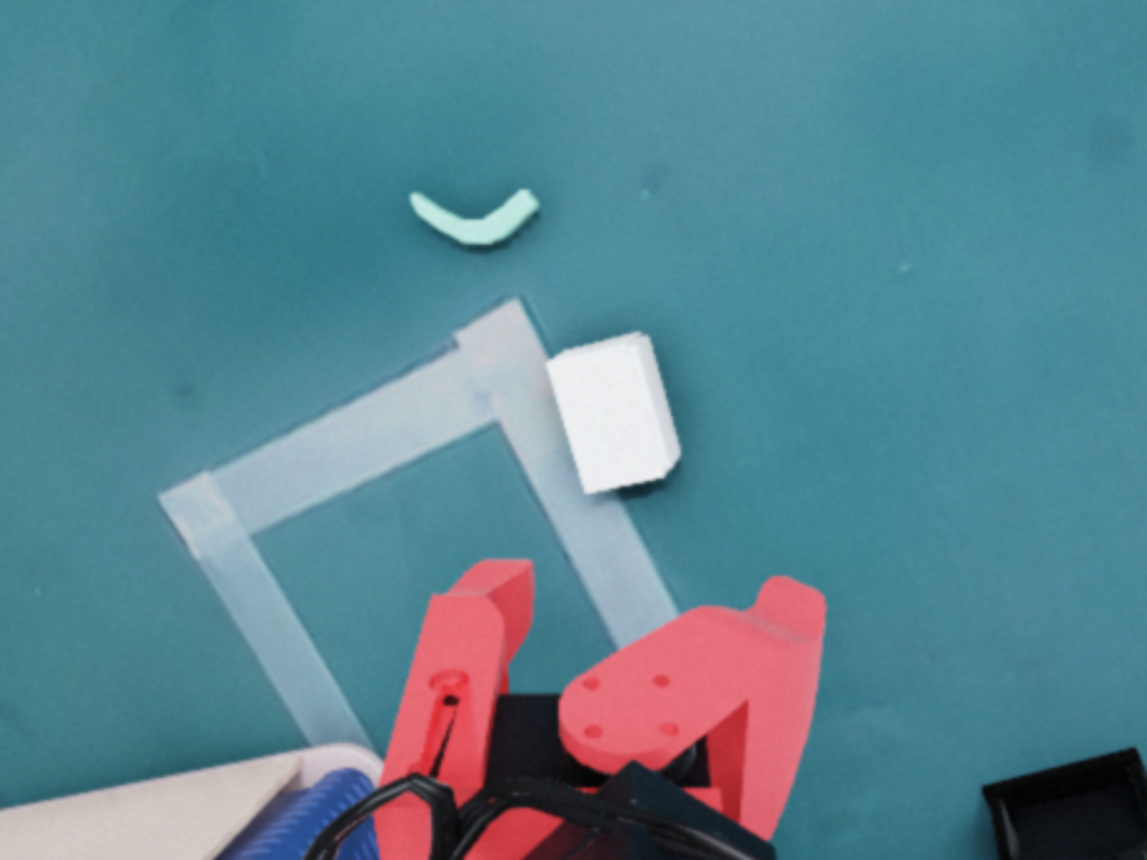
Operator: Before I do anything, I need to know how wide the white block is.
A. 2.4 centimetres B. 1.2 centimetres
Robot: A
